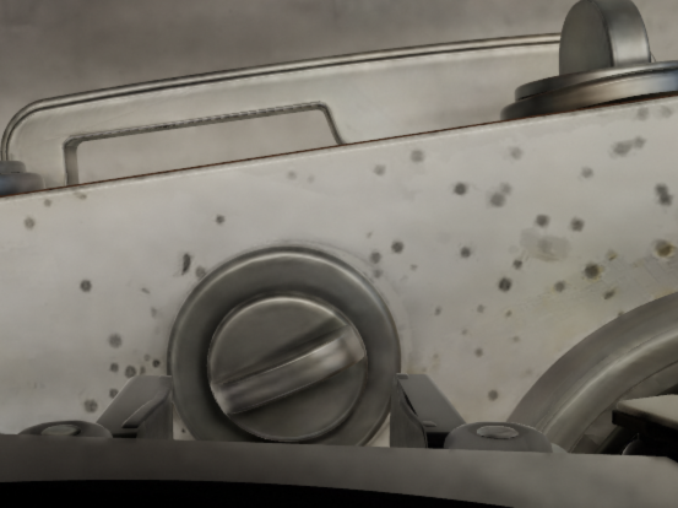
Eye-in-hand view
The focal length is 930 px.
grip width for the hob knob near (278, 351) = 4 cm
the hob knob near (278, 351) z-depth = 20 cm
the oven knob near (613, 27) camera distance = 24 cm
